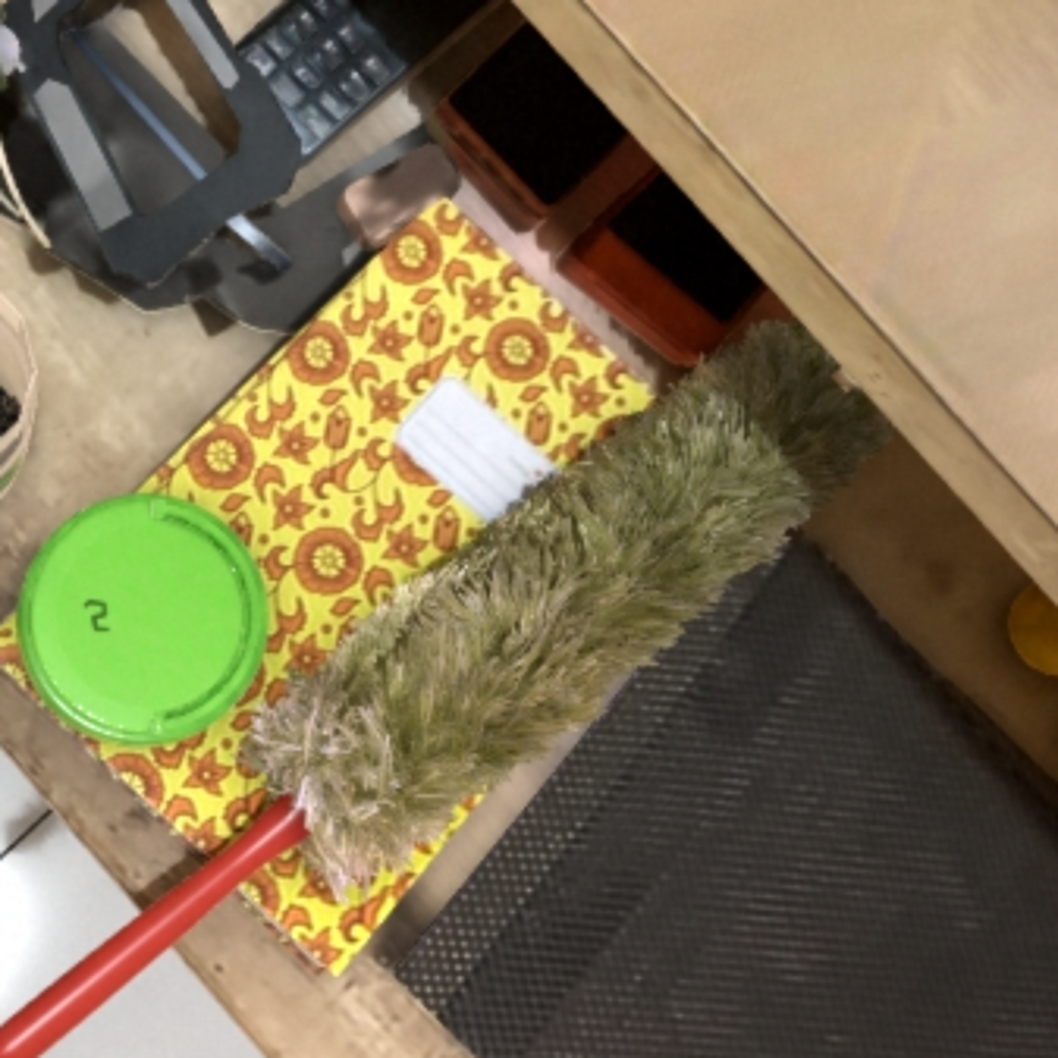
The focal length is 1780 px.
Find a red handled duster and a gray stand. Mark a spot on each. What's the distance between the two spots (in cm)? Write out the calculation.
Red handled duster: pixel (466, 698), depth ≈ 76.0 cm
Gray stand: pixel (218, 218), depth ≈ 81.4 cm
Offset in the image plane ≈ 23.6 cm
Depth offset = 81.4 - 76.0 = 5.4 cm
Total distance = √(offset in the image plane² + depth offset²) = √(23.6² + 5.4²) = 24.2 cm
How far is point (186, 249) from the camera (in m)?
0.82
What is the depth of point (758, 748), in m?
0.88
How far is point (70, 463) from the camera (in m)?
0.86
